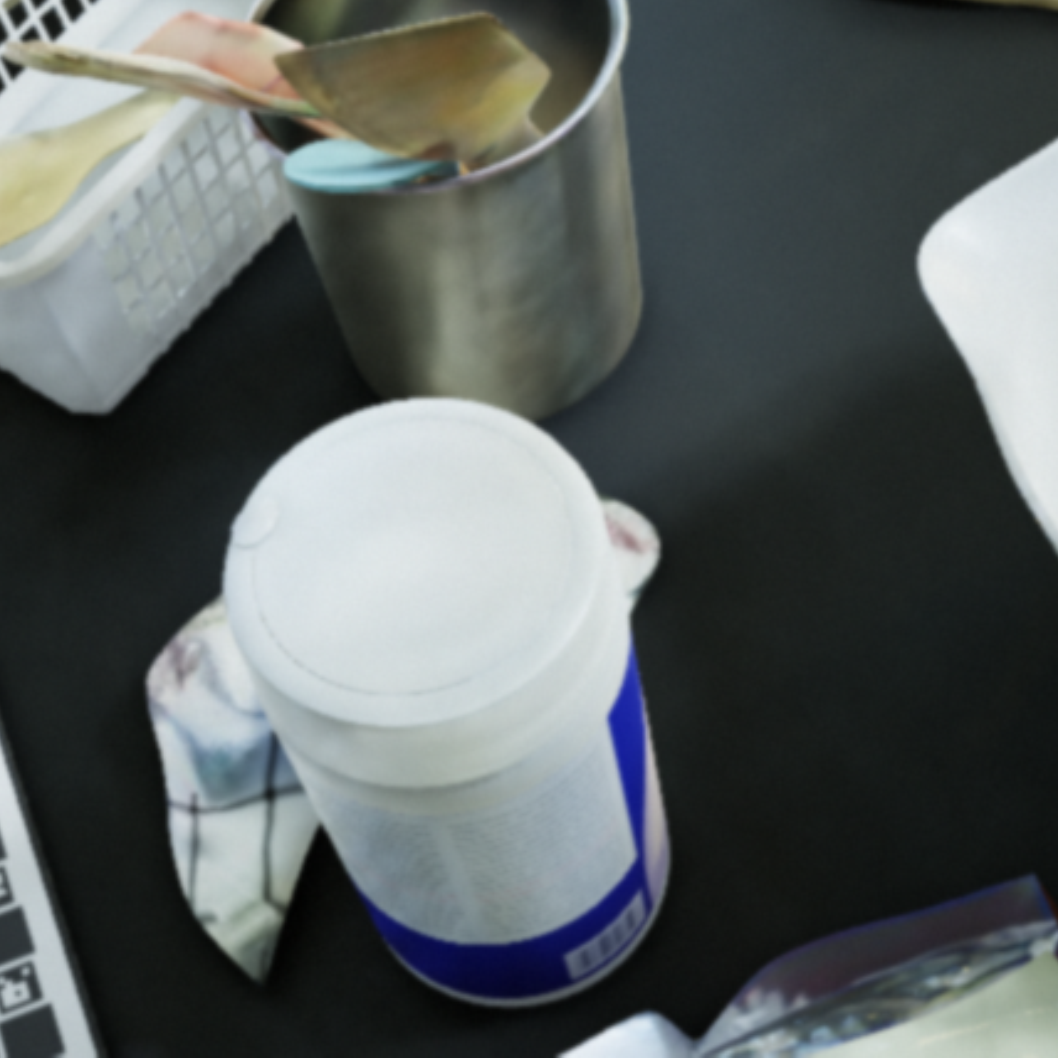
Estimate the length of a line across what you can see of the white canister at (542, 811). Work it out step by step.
Actual size ≈ 10.0 cm
Edge pixels: (351, 876), (657, 773)
Apparent size = √((657 − 351)² + (876 − 773)²) = 323 px
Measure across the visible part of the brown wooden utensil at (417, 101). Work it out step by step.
Actual size ≈ 6.9 cm
Edge pixels: (329, 119), (550, 75)
Apparent size = √((550 − 329)² + (119 − 75)²) = 225 px
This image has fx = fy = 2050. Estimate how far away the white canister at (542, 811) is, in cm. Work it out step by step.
Depth = focal length × actual size ÷ apparent size = 2050 × 10.0 ÷ 323 = 63.5 cm
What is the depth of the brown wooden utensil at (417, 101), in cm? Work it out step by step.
Depth = focal length × actual size ÷ apparent size = 2050 × 6.9 ÷ 225 = 62.9 cm
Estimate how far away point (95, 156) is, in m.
0.877
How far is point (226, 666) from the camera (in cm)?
75.0
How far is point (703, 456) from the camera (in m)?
0.800
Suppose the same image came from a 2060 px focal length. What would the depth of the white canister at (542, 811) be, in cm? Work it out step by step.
Depth = focal length × actual size ÷ apparent size = 2060 × 10.0 ÷ 323 = 63.8 cm
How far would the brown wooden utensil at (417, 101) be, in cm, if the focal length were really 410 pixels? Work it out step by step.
Depth = focal length × actual size ÷ apparent size = 410 × 6.9 ÷ 225 = 12.6 cm
